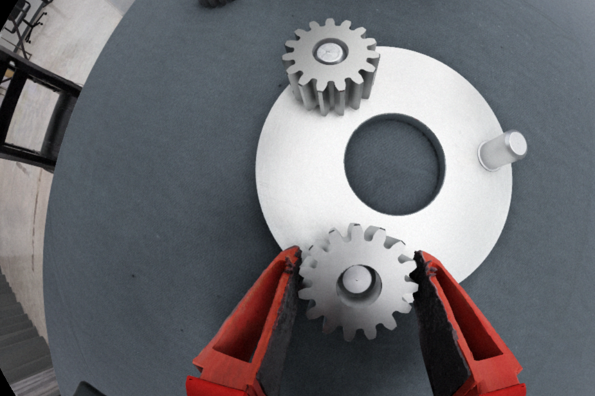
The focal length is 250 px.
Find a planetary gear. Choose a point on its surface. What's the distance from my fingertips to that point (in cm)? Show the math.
Where the fingertips would meet: at (355, 268), depth ≈ 10.1 cm
Planetary gear: at (345, 313), depth ≈ 8.1 cm
Forward = object depth − fingertip depth = 8.1 − 10.1 = -2.0 cm
Right of the fingertips ≈ -0.5 cm
Down from the fingertips ≈ 1.1 cm
Total distance = √(forward² + right² + down²) = √((-2.0)² + (-0.5)² + 1.1²) = 2.3 cm
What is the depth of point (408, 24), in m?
0.133
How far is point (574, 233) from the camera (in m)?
0.118
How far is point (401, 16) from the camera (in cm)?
13.3
